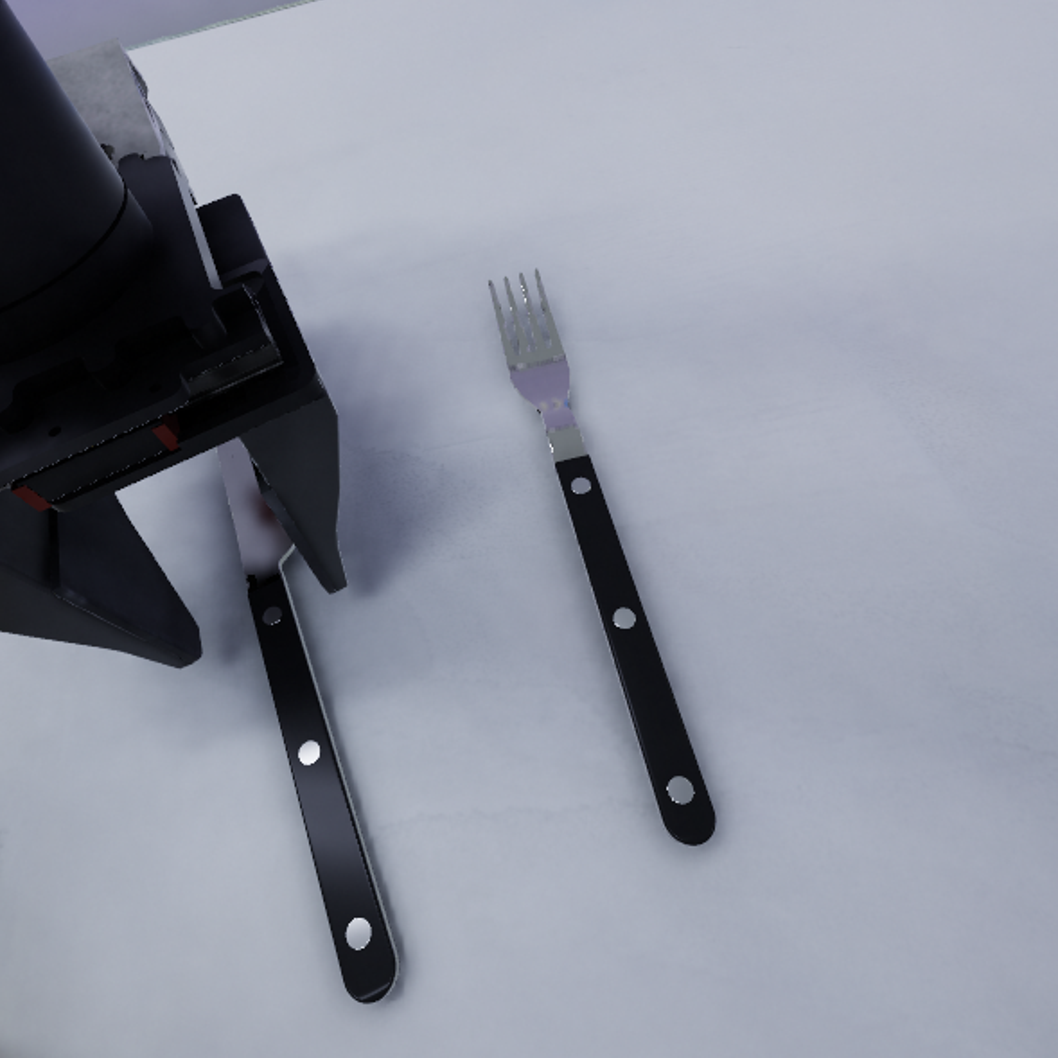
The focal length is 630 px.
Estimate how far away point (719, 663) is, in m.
0.183
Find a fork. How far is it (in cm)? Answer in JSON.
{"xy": [652, 710], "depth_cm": 17.2}
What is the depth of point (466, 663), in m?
0.194
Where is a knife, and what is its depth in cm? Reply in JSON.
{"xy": [295, 694], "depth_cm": 19.1}
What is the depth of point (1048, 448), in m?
0.203
